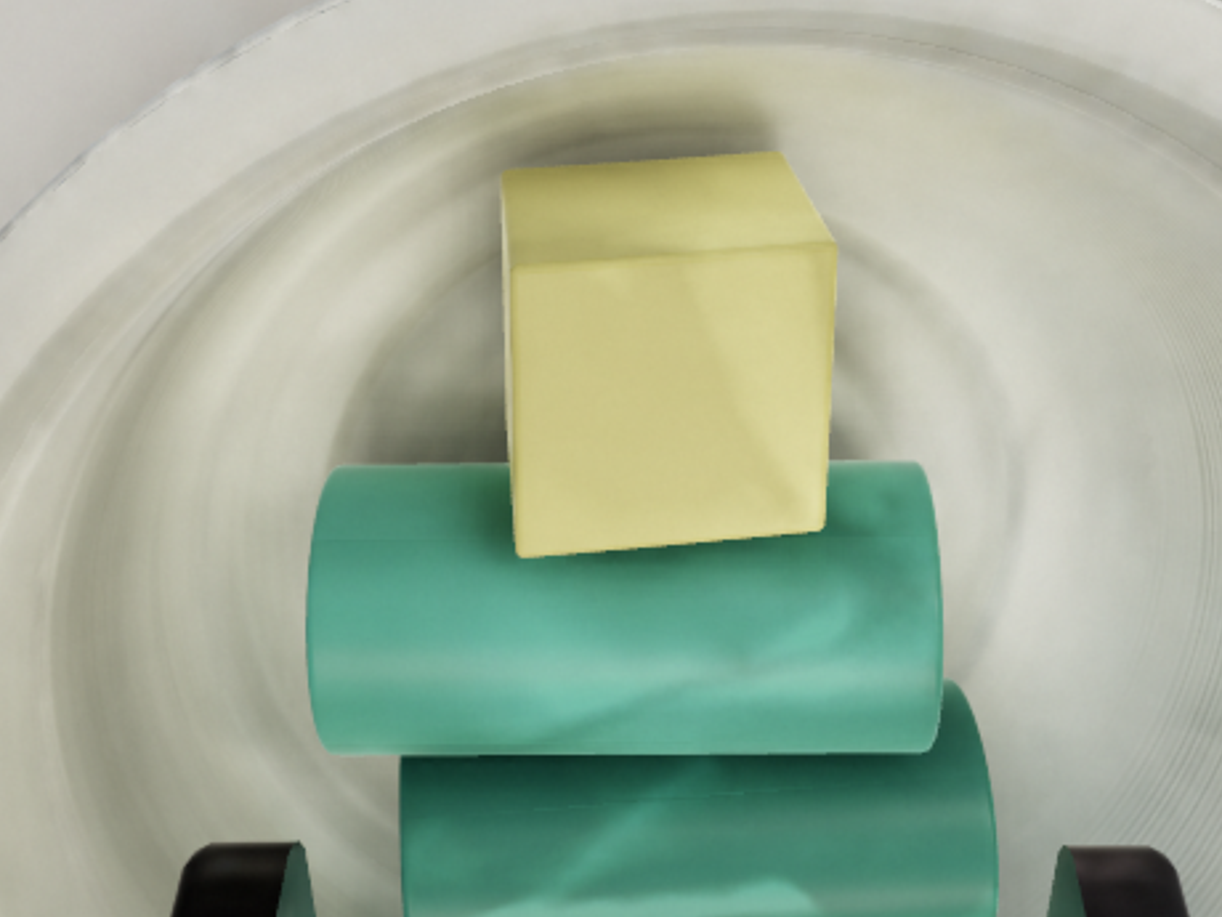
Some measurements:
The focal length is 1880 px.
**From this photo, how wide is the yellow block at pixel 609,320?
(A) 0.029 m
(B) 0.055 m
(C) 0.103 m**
A

